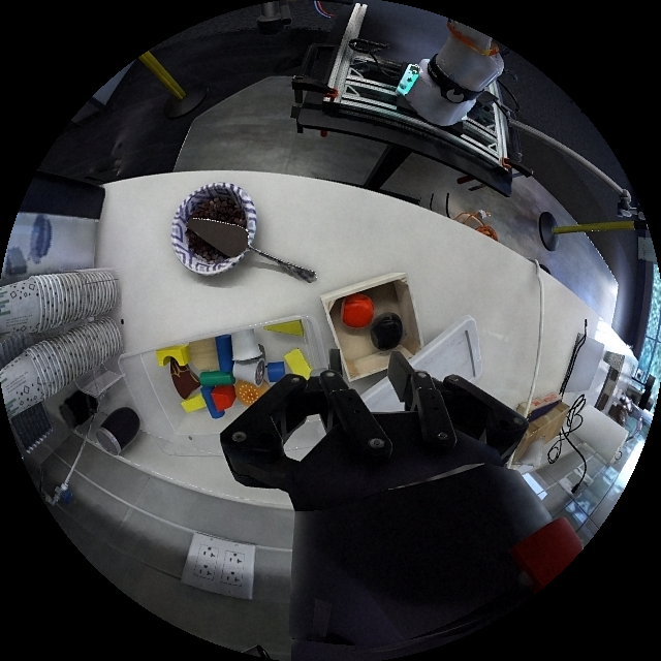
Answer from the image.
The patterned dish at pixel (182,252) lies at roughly 30.0 cm from the camera.
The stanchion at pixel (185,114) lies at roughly 79.8 cm from the camera.
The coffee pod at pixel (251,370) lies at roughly 34.6 cm from the camera.
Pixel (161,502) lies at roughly 27.7 cm from the camera.
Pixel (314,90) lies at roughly 29.8 cm from the camera.
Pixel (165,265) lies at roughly 33.1 cm from the camera.
